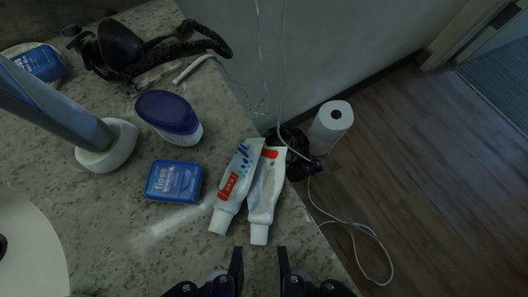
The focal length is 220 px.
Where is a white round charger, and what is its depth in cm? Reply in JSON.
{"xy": [103, 163], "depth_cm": 21.8}
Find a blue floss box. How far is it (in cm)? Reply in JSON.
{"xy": [163, 174], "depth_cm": 21.9}
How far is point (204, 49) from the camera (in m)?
0.289
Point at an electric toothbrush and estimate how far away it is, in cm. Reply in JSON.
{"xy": [71, 128], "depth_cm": 17.9}
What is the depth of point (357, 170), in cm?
111.8
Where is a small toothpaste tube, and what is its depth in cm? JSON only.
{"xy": [240, 175], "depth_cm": 21.5}
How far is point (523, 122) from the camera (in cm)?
121.4
